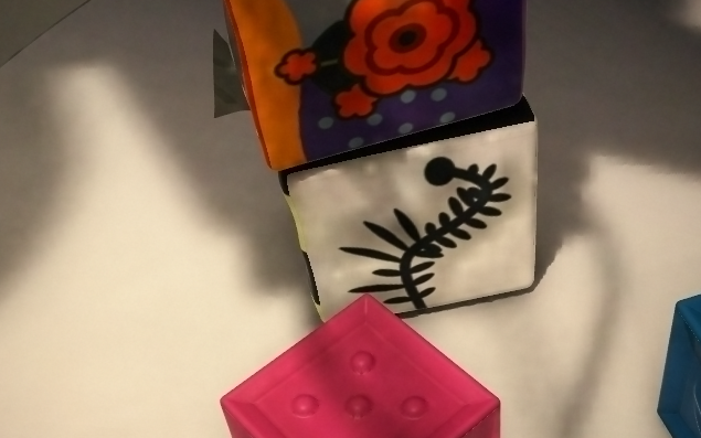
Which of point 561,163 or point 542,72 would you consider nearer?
point 561,163

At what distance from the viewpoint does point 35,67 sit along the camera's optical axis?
48.6 centimetres

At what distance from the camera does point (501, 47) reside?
0.917 ft

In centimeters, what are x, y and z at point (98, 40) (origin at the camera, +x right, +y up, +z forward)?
(-12.4, 8.8, 49.6)

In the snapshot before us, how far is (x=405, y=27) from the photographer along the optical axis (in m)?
0.264

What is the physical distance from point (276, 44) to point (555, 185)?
169 millimetres

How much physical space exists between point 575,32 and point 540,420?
208 mm

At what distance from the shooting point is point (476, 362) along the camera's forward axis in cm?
33.6

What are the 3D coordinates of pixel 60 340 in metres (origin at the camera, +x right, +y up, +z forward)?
(-0.104, -0.044, 0.362)

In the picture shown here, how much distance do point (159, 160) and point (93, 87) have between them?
0.068m

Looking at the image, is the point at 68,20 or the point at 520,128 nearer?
the point at 520,128

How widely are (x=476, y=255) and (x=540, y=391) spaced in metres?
0.048

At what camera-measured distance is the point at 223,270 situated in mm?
378

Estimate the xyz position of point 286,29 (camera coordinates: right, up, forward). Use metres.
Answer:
(-0.016, 0.048, 0.254)

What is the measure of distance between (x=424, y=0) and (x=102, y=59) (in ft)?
0.870

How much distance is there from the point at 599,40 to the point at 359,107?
209 millimetres

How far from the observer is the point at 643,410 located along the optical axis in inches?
12.46

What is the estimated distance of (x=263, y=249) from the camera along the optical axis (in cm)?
38.3

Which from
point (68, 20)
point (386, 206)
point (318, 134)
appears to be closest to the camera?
point (318, 134)

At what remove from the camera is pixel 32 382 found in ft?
1.149

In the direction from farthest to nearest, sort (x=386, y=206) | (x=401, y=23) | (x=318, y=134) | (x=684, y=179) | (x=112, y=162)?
(x=112, y=162) → (x=684, y=179) → (x=386, y=206) → (x=318, y=134) → (x=401, y=23)

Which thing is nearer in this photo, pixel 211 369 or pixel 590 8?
pixel 211 369

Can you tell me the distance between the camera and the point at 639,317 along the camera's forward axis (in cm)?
34.2
